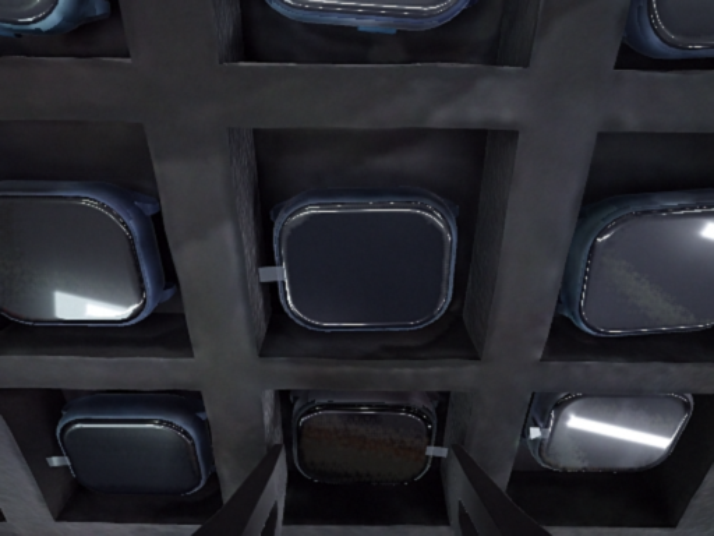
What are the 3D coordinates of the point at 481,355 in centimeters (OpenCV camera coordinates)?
(3.2, 2.2, 10.8)

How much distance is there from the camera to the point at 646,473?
0.154 m

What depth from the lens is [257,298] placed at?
10.8 cm

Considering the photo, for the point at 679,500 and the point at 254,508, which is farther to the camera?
the point at 679,500

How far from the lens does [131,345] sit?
0.368 feet

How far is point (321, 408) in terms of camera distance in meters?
0.125

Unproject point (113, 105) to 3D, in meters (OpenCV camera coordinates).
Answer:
(-0.047, -0.031, 0.081)

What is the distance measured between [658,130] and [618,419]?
0.285 feet

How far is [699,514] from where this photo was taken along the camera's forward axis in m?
0.136

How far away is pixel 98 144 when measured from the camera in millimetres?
105

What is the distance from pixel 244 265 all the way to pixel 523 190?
63 mm

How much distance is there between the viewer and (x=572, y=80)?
0.079 metres

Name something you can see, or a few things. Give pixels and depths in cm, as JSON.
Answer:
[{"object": "watch", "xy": [131, 454], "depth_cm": 13.4}]

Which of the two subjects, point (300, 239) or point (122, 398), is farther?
point (122, 398)

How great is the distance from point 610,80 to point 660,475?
0.140 metres

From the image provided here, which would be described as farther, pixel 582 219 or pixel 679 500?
pixel 679 500

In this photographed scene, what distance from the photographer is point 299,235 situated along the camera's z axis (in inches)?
3.94

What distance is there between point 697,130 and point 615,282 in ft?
0.126
